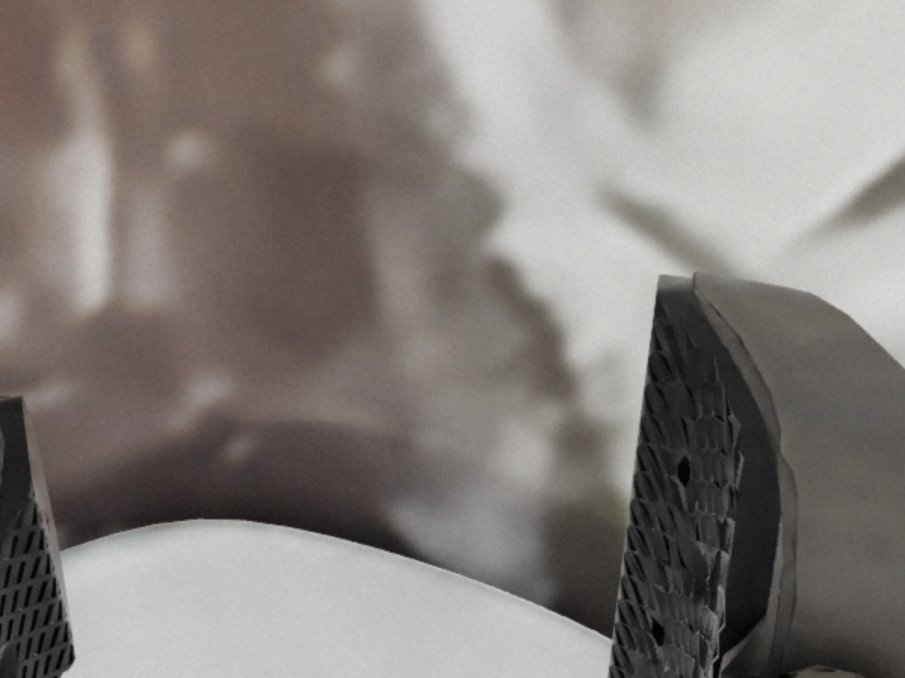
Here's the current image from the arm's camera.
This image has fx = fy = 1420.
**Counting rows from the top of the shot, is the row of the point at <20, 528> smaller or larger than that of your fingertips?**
Larger.

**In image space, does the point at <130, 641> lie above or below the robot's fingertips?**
Below.

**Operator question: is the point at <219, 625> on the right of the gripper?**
No.

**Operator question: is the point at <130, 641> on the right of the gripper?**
No.

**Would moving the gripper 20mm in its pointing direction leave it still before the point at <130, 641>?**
No.

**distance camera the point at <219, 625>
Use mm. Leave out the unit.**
171

